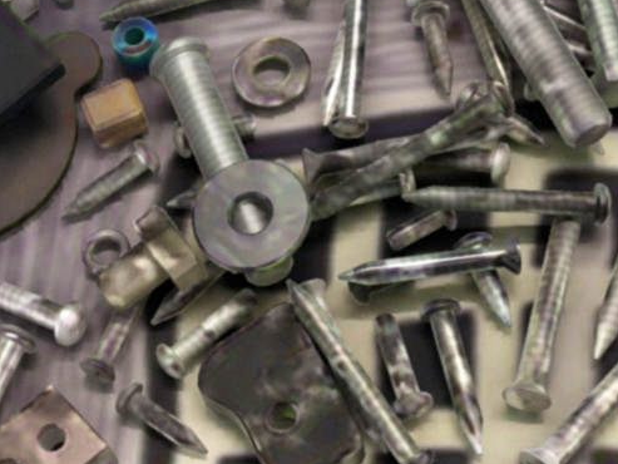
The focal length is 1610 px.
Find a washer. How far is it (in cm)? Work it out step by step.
Location: (248, 64)
Edges: (230, 72), (310, 72)
Apparent span = 310 - 230 = 80 px
Real span: about 1.1 cm
Depth = focal length * real span / apparent span = 1610 * 1.1 / 80 = 22.1 cm
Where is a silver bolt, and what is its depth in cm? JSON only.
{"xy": [212, 128], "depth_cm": 21.7}
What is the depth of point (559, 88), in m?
0.209
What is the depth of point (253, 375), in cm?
20.7
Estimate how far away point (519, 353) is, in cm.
20.8
